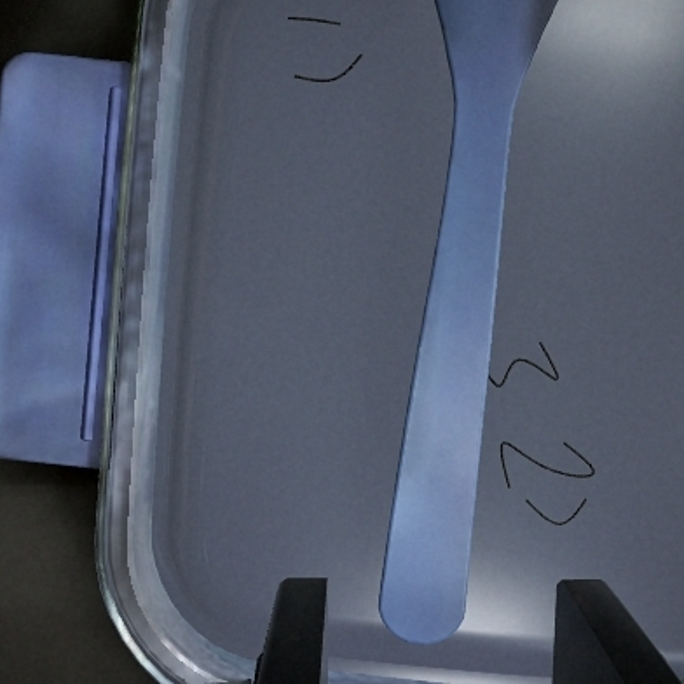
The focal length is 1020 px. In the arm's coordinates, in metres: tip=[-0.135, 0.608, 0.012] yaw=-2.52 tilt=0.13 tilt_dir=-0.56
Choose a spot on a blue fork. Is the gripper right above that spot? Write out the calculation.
Blue fork: pixel (489, 81)
Going straight down, the gripper lands at: (422, 550)
Error right in the picture: about 0.013 m
Error up in the picture: about 0.092 m
Picture right, in the arm's axes = (cos(yaw), sin(yaw)) = (cos(-2.52), sin(-2.52)) = (-0.813, -0.582)
Picture up, in the arm's axes = (-sin(yaw), cos(yaw)) = (0.582, -0.813)
Move = error right * picture right + error up * picture up = 0.013 * (-0.813, -0.582) + 0.092 * (0.582, -0.813) = (0.043, -0.082) m
Goal = tip + move = (-0.135, 0.608) + (0.043, -0.082) = (-0.092, 0.526) m
Distance to move = sqrt(0.043^2 + (-0.082)^2) = 0.093 m
Lined up (within 0.02 m)? 0.093 >= 0.02, so no
